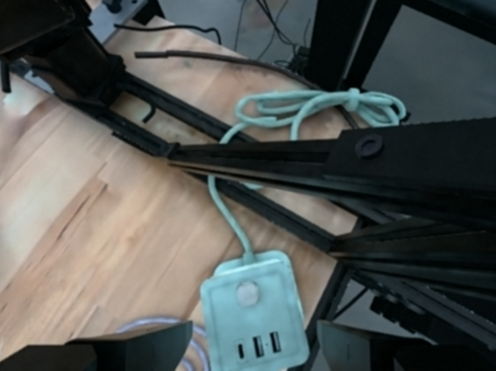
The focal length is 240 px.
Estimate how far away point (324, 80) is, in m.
0.558
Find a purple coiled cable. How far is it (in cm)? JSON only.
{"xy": [137, 322], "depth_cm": 23.7}
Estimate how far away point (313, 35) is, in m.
0.473
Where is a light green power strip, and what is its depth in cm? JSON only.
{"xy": [272, 319], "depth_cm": 16.3}
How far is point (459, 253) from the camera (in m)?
0.076
